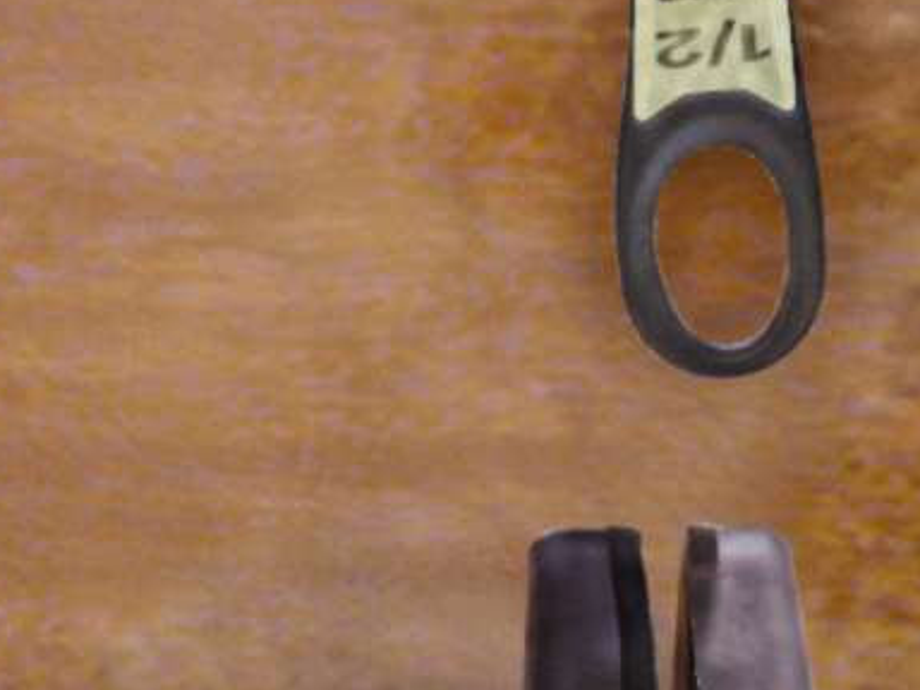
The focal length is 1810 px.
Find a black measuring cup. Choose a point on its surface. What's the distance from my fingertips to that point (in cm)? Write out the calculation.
Where the fingertips would meet: pixel (666, 634), depth ≈ 11.5 cm
Black measuring cup: pixel (705, 94), depth ≈ 19.0 cm
Forward = object depth - fingertip depth = 19.0 - 11.5 = 7.5 cm
Right of the fingertips ≈ 0.8 cm
Down from the fingertips ≈ -5.1 cm
Distance = sqrt(forward^2 + right^2 + down^2) = sqrt(7.5^2 + 0.8^2 + (-5.1)^2) = 9.1 cm
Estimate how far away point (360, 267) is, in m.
0.24
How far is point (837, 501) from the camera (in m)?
0.25
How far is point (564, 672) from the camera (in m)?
0.10
